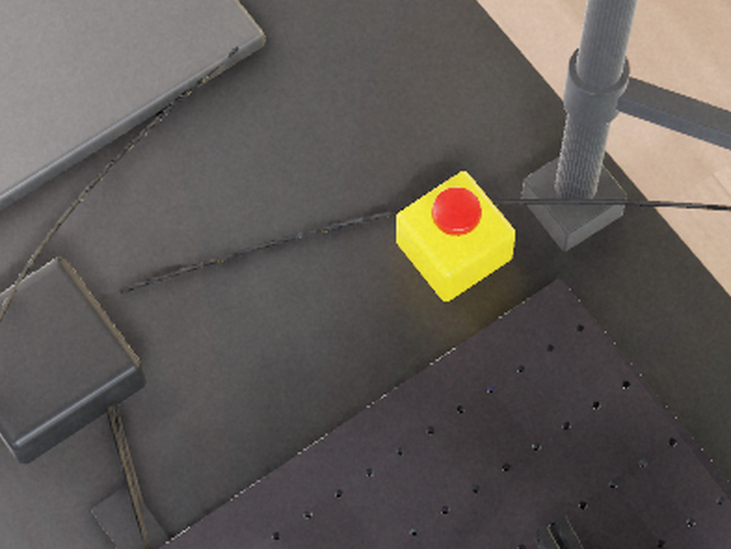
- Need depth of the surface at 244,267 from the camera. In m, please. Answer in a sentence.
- It's roughly 1.67 metres from the lens.
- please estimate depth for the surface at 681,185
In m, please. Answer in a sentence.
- It's about 2.53 metres away.
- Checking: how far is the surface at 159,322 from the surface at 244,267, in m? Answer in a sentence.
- They're about 0.08 metres apart.
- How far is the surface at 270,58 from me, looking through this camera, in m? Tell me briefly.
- Around 1.75 metres.
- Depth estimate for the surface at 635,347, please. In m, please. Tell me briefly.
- 1.64 metres or so.
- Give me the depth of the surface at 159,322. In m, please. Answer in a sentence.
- The camera is 1.65 metres from the surface at 159,322.
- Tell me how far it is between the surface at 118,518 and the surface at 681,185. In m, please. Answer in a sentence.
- It comes to 1.15 metres.
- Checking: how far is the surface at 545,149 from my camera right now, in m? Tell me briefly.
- Looks like 1.71 metres.
